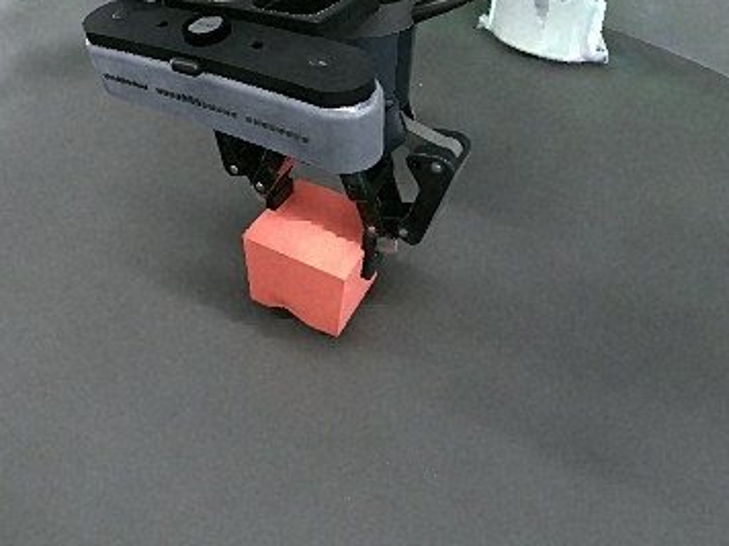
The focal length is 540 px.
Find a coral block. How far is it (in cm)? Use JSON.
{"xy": [287, 244], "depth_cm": 29.9}
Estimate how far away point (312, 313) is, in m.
0.32
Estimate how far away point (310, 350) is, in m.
0.33
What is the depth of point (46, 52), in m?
0.69
